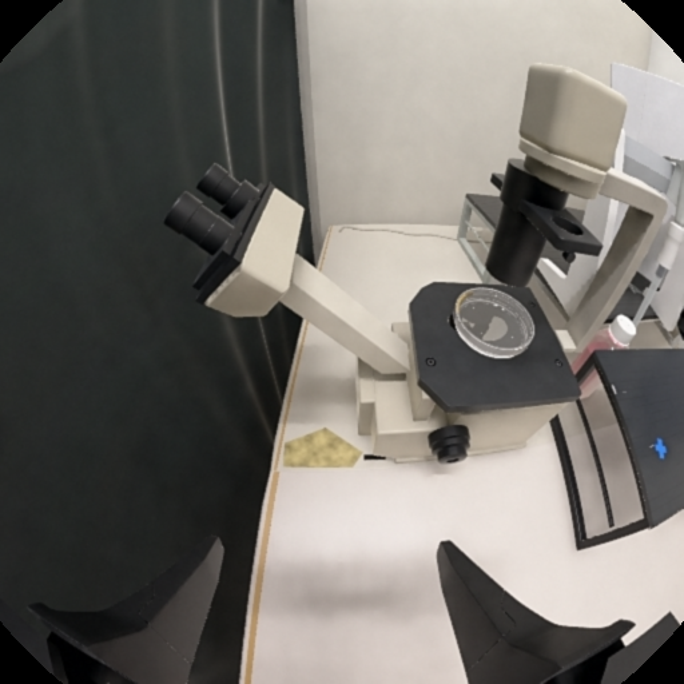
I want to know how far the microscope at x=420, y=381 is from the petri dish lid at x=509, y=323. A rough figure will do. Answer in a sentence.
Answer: The distance separating the microscope at x=420, y=381 and the petri dish lid at x=509, y=323 is roughly 12 centimetres.
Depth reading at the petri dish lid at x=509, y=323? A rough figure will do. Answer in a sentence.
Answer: The petri dish lid at x=509, y=323 sits 29 centimetres from the camera.
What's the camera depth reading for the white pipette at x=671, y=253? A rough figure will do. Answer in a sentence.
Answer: The estimated depth of the white pipette at x=671, y=253 from the camera is 22 centimetres.
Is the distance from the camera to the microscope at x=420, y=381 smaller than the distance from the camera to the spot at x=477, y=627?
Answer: nope
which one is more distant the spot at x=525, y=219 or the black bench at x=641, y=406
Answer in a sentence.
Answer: Of the spot at x=525, y=219 and the black bench at x=641, y=406, the one farther from the camera is the black bench at x=641, y=406.
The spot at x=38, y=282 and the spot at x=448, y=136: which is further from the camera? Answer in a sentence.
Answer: Between the spot at x=38, y=282 and the spot at x=448, y=136, the object deeper in the scene is the spot at x=448, y=136.
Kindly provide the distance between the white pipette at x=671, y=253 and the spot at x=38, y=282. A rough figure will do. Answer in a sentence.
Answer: A string stretched from the white pipette at x=671, y=253 to the spot at x=38, y=282 would measure 67 centimetres.
